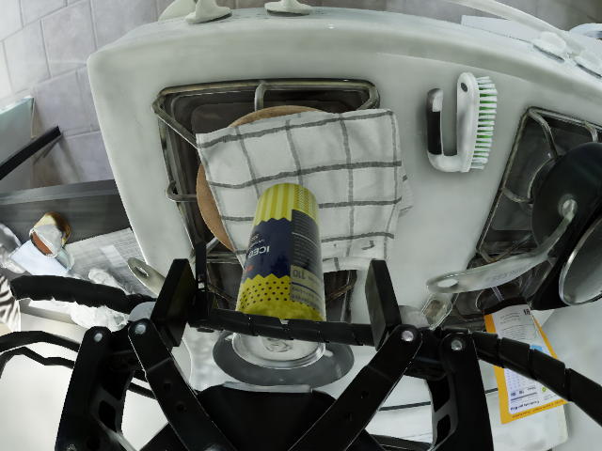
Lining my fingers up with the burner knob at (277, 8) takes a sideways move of 12 mm left.
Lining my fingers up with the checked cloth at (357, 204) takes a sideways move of 62 mm right.
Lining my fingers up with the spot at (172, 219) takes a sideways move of 148 mm left.
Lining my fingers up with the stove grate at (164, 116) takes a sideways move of 111 mm left.
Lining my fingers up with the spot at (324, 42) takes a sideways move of 31 mm right.
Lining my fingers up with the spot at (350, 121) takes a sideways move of 49 mm right.
